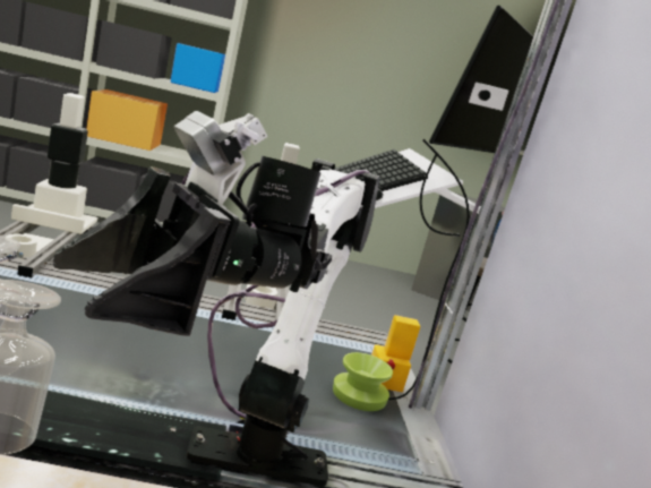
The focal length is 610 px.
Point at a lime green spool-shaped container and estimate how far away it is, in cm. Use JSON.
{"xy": [351, 385], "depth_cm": 110.0}
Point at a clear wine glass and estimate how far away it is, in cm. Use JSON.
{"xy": [3, 384], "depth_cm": 43.1}
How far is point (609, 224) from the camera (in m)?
0.716
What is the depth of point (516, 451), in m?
0.803
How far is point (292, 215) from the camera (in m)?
0.559
